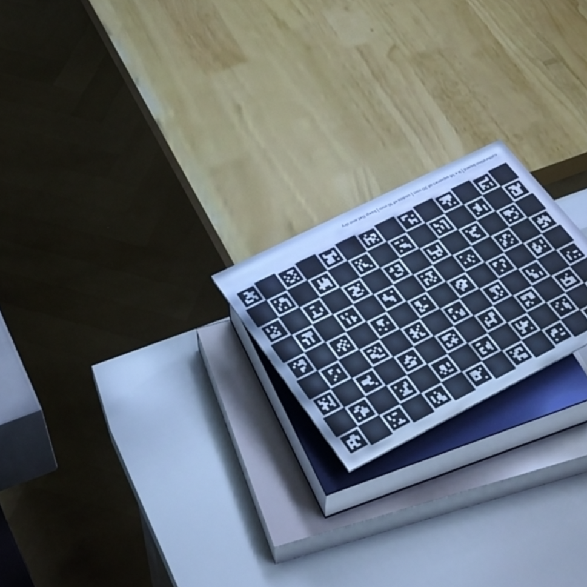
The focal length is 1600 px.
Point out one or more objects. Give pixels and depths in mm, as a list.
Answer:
- white book (229, 372): 1374 mm

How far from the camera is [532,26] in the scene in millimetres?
1726

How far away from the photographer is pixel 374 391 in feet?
4.213

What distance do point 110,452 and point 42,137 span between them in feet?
1.985

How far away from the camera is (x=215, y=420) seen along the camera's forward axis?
4.529ft

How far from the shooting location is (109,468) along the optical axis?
7.161 feet

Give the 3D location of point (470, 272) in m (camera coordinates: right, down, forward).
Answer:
(0.150, -0.017, 1.354)

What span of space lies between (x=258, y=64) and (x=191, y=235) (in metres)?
0.763

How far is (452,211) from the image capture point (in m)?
1.391

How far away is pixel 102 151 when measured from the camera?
2535 millimetres

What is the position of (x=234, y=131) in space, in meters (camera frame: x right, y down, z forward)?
(-0.060, -0.165, 1.633)

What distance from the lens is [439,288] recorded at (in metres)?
1.344

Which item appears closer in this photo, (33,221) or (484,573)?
(484,573)

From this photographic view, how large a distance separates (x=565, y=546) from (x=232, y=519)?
27.3 centimetres

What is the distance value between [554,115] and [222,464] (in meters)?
0.549

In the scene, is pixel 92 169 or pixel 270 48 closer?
pixel 270 48

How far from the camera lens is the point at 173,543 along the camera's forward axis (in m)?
1.309
